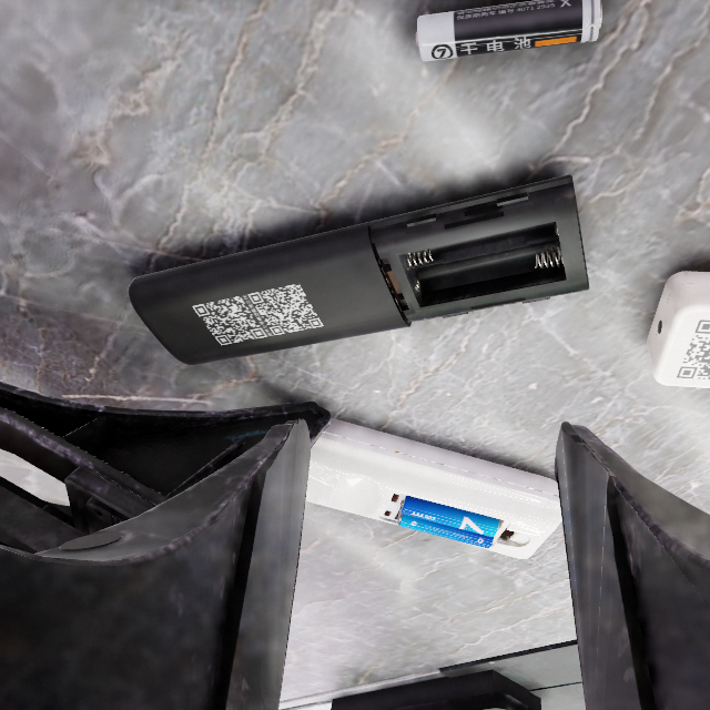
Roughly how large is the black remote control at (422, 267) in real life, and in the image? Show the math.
True span ~ 14.8 cm
Opposite edges: (151, 330), (581, 231)
Span in pixels = sqrt((581 - 151)**2 + (330 - 231)**2) = 441 px
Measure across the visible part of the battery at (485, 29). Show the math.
True span ~ 4.3 cm
Opposite edges: (416, 38), (602, 16)
Span in pixels = sqrt((602 - 416)**2 + (38 - 16)**2) = 187 px
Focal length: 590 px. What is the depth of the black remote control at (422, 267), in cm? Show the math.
Depth = focal length * true span / span in pixels = 590 * 14.8 / 441 = 19.8 cm
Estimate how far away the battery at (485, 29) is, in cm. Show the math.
Depth = focal length * true span / span in pixels = 590 * 4.3 / 187 = 13.6 cm
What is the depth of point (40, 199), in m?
0.193
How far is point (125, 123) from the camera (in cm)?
17.2
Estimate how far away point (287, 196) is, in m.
0.184
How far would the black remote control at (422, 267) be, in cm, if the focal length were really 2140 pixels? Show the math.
Depth = focal length * true span / span in pixels = 2140 * 14.8 / 441 = 71.8 cm
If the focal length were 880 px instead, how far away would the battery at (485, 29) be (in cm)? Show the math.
Depth = focal length * true span / span in pixels = 880 * 4.3 / 187 = 20.2 cm
